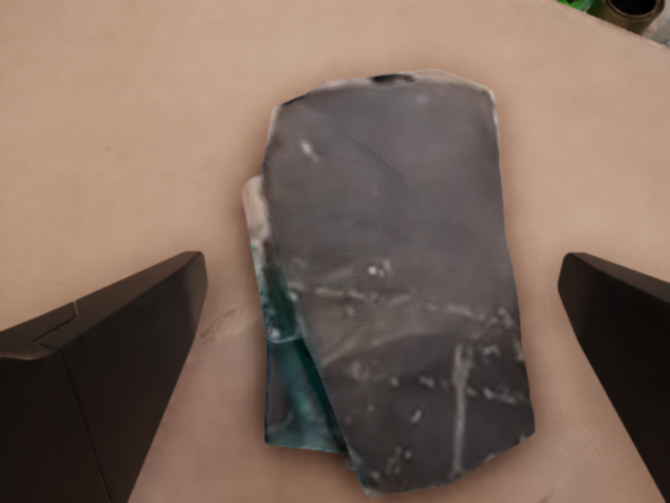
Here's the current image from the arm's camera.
Operator: How far is it from the dark grey slab at [350, 307] over to point [450, 345]? (Unit: inches) Just the number.
Robot: 1.0
Operator: Please report the distance between the lens and the dark grey slab at [350, 307]. (Unit: inches) Just the number.
Robot: 4.4
Operator: Which is nearest the camera out of point [601, 362] and point [254, 247]?
Robot: point [601, 362]
Operator: Which lies at the greater depth: point [426, 121] or point [441, 443]?
Robot: point [426, 121]
Operator: Figure out whether point [664, 486] or point [47, 358] is nearer the camera.
Robot: point [47, 358]
Operator: Please tell me the depth of point [450, 345] as seen from the camera. (Unit: inches) Just the number.
Robot: 4.4
Operator: Not the pixel distance, the real one: how far is point [426, 121] from point [254, 247]? (Unit: inches) Just the number.
Robot: 2.2
